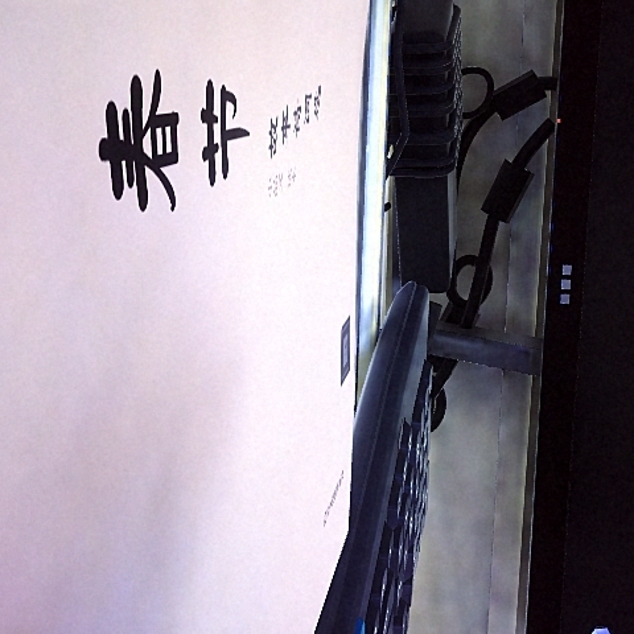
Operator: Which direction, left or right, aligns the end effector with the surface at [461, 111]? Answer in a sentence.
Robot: With the gripper as reference, the surface at [461, 111] sits to the right.
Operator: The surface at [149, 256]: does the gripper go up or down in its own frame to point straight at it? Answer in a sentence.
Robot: In the tool frame, the vertical direction toward the surface at [149, 256] is up.
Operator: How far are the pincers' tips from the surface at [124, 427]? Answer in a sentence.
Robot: The surface at [124, 427] sits 3cm from the gripper's fingertips.
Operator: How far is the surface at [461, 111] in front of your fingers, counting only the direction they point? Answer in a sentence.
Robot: Along the tool axis, the surface at [461, 111] sits beyond the tool tip by 42cm.
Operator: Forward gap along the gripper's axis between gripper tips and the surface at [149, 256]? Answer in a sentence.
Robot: Along the gripper's pointing direction, the surface at [149, 256] lies ahead of the fingertips by 2cm.
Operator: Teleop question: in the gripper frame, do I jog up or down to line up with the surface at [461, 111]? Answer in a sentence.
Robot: In the gripper's own frame, the vertical direction toward the surface at [461, 111] is down.
